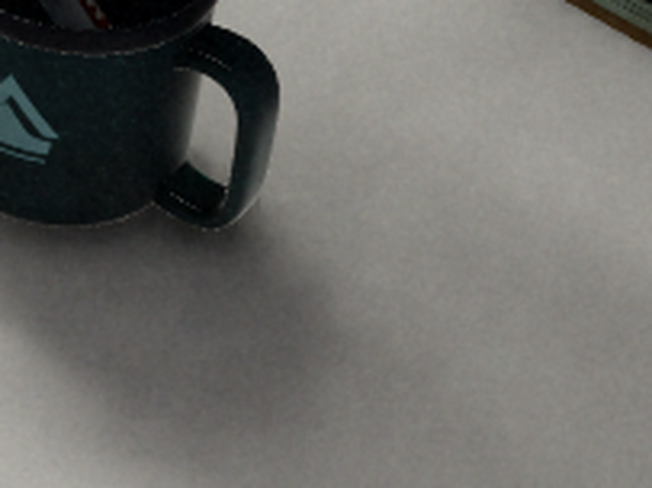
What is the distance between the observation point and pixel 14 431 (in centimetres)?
53.0

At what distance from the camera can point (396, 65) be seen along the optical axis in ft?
2.29

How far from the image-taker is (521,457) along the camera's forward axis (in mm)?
561

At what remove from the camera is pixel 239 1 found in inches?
27.96

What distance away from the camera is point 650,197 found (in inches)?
26.30

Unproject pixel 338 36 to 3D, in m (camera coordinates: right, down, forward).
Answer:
(0.005, -0.087, 0.705)

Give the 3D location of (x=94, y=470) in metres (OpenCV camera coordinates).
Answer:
(-0.073, 0.071, 0.525)

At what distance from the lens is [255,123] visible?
1.835 feet

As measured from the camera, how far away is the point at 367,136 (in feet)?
2.17

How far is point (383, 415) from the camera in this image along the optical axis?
563mm

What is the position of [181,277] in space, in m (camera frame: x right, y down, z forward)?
(-0.051, 0.012, 0.591)

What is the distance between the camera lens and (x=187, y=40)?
21.97 inches
